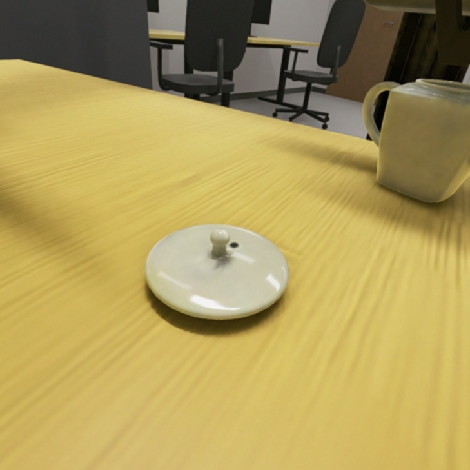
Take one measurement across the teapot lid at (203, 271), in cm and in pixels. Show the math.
Actual size ≈ 5.5 cm
Edge pixels: (145, 271), (288, 271)
Apparent size = 288 - 145 = 143 px
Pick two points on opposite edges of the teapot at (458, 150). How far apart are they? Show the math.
Actual size ≈ 7.3 cm
Edge pixels: (453, 193), (468, 83)
Apparent size = √((468 - 453)² + (193 - 83)²) = 111 px
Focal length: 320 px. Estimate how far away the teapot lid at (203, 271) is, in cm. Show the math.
Distance = focal length · actual size / apparent size = 320 · 5.5 / 143 = 12.3 cm
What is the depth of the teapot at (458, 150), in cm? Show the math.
Distance = focal length · actual size / apparent size = 320 · 7.3 / 111 = 21.0 cm
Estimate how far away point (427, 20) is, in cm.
43.1
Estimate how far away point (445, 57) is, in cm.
16.6
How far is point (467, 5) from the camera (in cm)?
31.9
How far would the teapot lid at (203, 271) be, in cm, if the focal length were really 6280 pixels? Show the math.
Distance = focal length · actual size / apparent size = 6280 · 5.5 / 143 = 241.5 cm
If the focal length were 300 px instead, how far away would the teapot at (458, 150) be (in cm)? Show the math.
Distance = focal length · actual size / apparent size = 300 · 7.3 / 111 = 19.7 cm
